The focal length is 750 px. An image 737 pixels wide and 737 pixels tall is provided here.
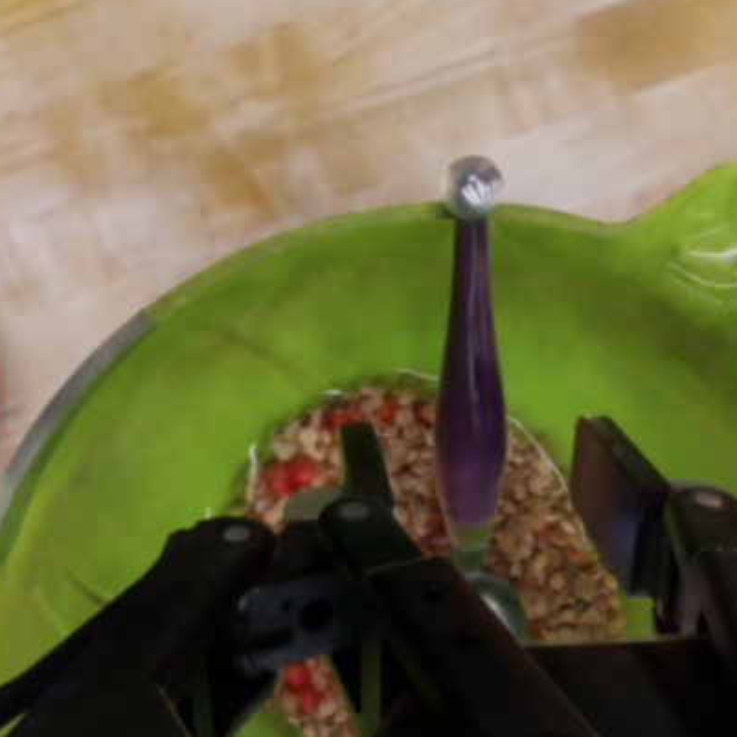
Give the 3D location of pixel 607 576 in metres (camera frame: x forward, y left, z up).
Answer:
(0.219, -0.068, -0.059)

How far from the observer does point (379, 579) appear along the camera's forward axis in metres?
0.095

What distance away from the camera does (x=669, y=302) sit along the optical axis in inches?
6.35

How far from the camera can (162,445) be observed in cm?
19.3

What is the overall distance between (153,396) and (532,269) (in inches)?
3.67

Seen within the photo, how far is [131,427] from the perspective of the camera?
0.178 meters

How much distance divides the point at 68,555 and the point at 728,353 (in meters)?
0.154

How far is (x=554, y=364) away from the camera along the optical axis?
0.204 meters

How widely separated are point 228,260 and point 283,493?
9.8cm

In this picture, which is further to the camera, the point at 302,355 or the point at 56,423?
the point at 302,355

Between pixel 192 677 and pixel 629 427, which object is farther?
pixel 629 427

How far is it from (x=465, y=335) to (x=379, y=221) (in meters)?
0.027

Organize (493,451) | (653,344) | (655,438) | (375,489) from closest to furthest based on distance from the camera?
(375,489)
(493,451)
(653,344)
(655,438)

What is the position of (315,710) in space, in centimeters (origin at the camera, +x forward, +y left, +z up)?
(22.1, 1.6, -10.0)

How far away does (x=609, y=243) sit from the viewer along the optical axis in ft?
0.460

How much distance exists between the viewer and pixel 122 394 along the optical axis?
0.164m

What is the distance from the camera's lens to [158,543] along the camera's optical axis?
204mm
